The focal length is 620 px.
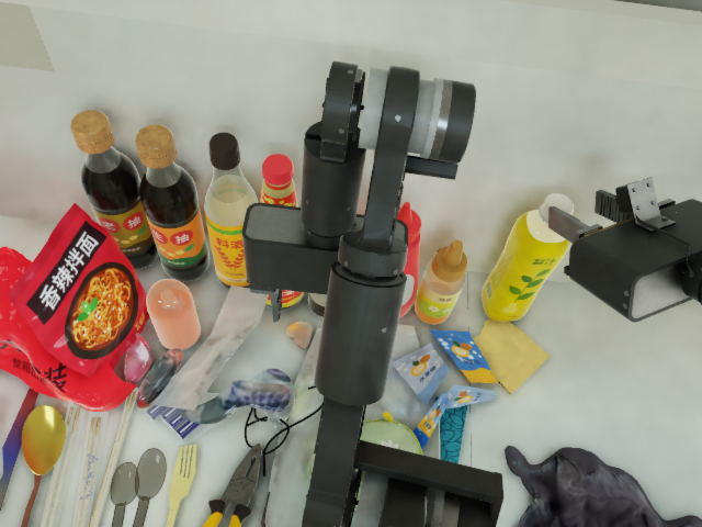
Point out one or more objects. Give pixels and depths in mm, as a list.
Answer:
- gray plastic spoon (154, 483): 663 mm
- red noodle bag (90, 277): 668 mm
- peach plastic cup (169, 325): 696 mm
- tan yellow sheet (527, 356): 782 mm
- whitish plastic packet (235, 310): 739 mm
- blue snack packet (425, 380): 721 mm

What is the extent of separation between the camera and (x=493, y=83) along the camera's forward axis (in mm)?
581

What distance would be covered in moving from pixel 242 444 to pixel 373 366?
11.17 inches

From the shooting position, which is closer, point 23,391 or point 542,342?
point 23,391

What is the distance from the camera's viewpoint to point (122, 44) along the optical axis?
0.581 meters

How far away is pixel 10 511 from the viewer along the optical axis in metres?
0.642

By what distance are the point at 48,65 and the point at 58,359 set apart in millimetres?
296

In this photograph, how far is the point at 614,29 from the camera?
20.57 inches

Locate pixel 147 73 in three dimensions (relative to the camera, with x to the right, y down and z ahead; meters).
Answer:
(-0.198, -0.185, 0.607)

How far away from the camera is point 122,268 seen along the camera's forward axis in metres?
0.702

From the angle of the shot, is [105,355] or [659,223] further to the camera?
[105,355]

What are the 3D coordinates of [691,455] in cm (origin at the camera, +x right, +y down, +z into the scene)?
(40.0, 22.5, 73.3)

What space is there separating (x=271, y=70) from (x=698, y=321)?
64.6 centimetres

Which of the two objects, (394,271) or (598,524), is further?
(598,524)

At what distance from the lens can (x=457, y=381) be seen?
2.492 ft

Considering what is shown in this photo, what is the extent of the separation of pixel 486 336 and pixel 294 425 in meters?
0.268

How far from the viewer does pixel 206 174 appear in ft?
2.382

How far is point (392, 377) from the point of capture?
744 millimetres
